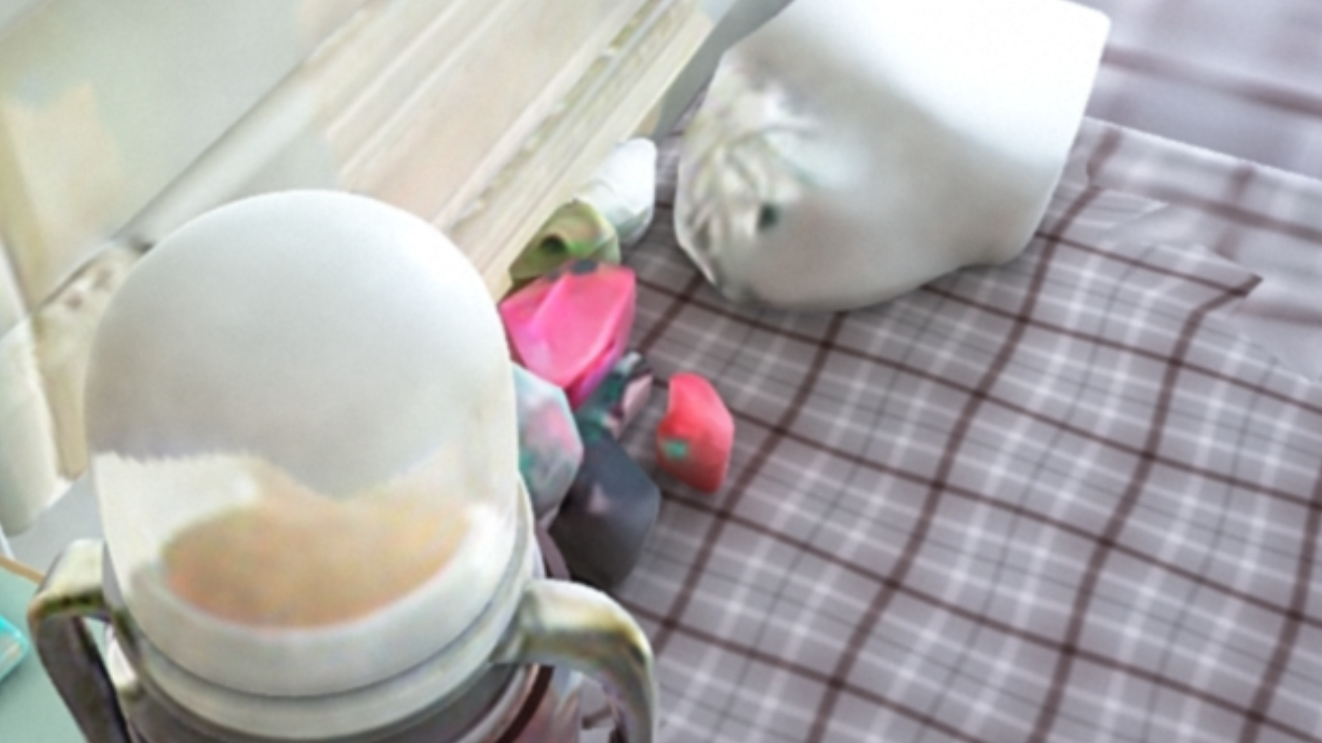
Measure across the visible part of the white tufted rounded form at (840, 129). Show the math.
True span: about 18.2 cm
Edge pixels: (710, 82), (1047, 204)
Span in pixels = sqrt((1047 - 710)^2 + (204 - 82)^2) = 358 px
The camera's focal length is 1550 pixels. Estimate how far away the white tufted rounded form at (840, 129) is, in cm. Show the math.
Distance = focal length * true span / span in pixels = 1550 * 18.2 / 358 = 78.8 cm
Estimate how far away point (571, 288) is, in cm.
73.6
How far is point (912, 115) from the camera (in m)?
0.732
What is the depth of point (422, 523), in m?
0.219
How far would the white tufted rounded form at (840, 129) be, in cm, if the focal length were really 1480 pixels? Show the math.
Distance = focal length * true span / span in pixels = 1480 * 18.2 / 358 = 75.2 cm
